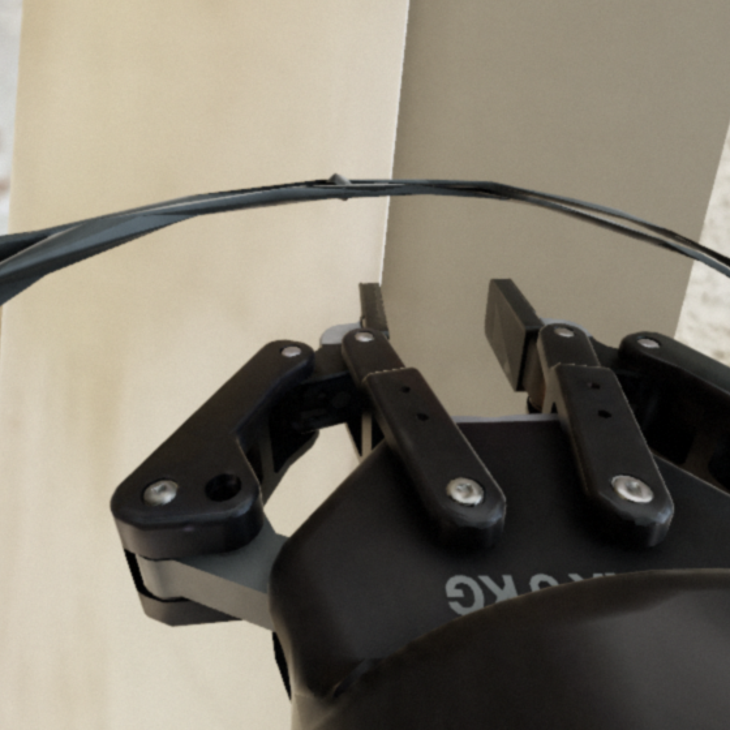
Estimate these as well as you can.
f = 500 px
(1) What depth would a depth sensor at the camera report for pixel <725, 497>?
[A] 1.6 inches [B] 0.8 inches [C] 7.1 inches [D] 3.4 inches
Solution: D
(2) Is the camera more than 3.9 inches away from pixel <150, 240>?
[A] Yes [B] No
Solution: A
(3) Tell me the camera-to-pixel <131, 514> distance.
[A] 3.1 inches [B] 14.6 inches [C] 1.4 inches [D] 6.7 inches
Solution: A
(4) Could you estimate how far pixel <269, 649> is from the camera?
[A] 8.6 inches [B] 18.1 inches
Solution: A
